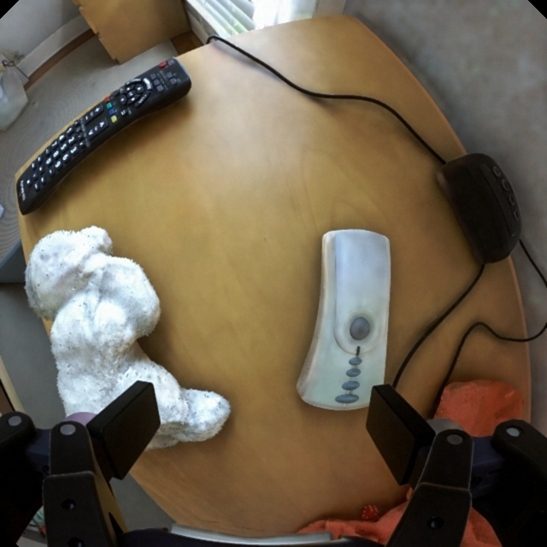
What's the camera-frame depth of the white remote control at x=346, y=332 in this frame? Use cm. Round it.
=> 16 centimetres
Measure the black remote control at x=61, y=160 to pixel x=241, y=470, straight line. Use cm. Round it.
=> 33 centimetres
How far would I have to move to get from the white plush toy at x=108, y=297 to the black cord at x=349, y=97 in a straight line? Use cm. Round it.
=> 24 centimetres
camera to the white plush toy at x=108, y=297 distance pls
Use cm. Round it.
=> 14 centimetres
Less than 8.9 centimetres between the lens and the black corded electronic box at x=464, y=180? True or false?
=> False
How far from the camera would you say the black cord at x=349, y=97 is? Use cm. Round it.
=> 18 centimetres
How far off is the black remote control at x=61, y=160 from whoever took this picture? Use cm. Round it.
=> 16 centimetres
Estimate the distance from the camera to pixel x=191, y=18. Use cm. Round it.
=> 84 centimetres
